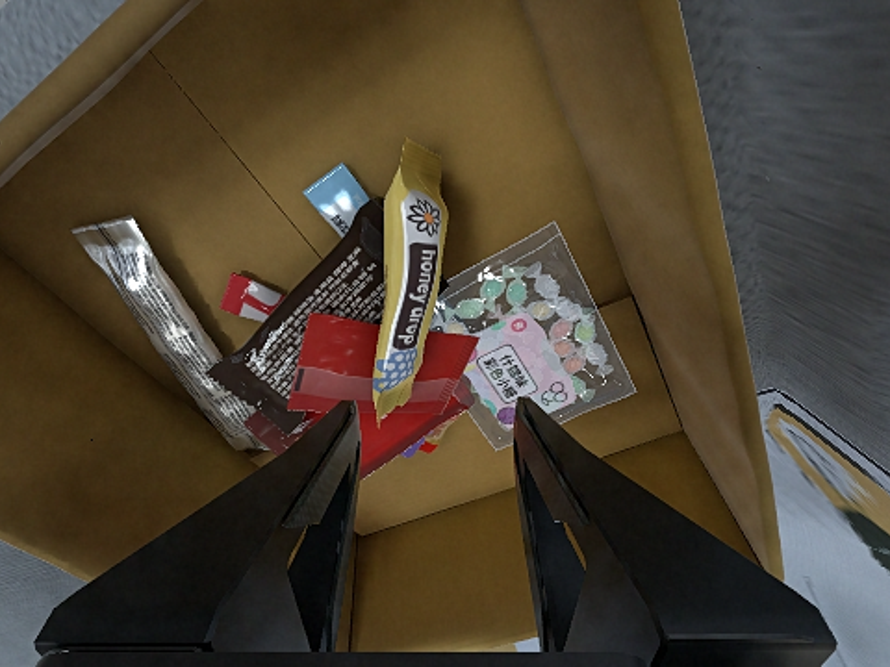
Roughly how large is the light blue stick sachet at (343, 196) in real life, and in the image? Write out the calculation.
Actual size ≈ 2.2 cm
Edges: (321, 214), (359, 184)
Size in the image = √((359 - 321)² + (214 - 184)²) = 48 px
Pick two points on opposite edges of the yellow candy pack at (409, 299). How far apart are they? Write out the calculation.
Actual size ≈ 11.3 cm
Edges: (403, 405), (420, 144)
Size in the image = √((420 - 403)² + (405 - 144)²) = 262 px
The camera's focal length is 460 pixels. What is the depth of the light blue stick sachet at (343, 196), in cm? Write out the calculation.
Depth = focal length · actual size / size in the image = 460 · 2.2 / 48 = 21.1 cm
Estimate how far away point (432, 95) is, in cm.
18.0
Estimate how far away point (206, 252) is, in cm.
22.1
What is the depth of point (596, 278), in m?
0.23
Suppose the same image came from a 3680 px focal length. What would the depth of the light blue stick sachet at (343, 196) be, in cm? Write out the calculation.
Depth = focal length · actual size / size in the image = 3680 · 2.2 / 48 = 168.7 cm
